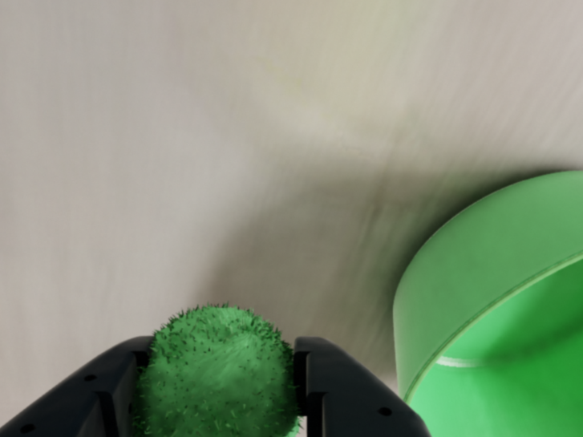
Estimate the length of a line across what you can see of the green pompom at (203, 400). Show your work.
True span: about 2.4 cm
Endpoints: (134, 412), (298, 386)
Span in pixels = sqrt((298 - 134)^2 + (412 - 386)^2) = 166 px
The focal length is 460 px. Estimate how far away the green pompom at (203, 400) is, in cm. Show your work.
Depth = focal length * true span / span in pixels = 460 * 2.4 / 166 = 6.7 cm
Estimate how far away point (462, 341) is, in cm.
17.5
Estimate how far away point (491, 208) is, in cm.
12.8
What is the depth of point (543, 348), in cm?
18.3
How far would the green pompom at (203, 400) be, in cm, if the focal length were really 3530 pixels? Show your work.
Depth = focal length * true span / span in pixels = 3530 * 2.4 / 166 = 51.0 cm
